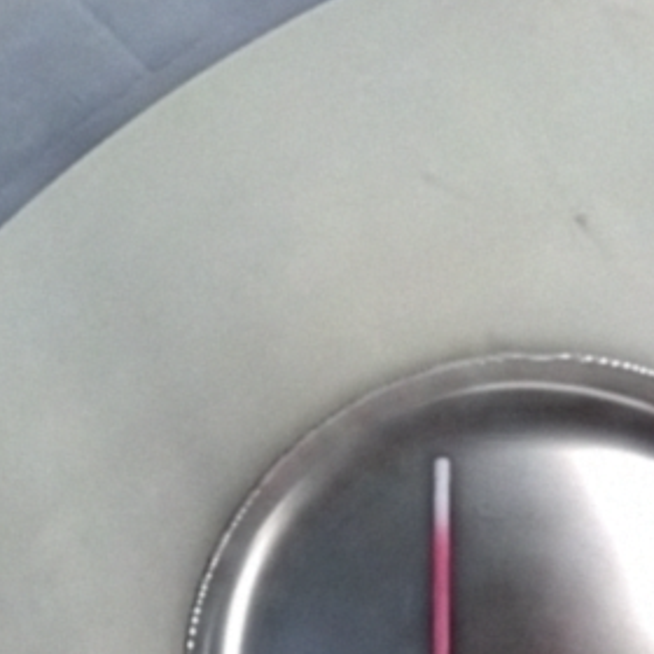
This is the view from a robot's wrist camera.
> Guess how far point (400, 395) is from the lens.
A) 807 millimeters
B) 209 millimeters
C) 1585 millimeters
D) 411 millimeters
B) 209 millimeters
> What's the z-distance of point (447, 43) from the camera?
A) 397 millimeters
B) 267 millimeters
B) 267 millimeters
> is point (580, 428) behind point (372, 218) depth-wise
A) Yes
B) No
B) No
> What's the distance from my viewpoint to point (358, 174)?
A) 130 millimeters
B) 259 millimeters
B) 259 millimeters
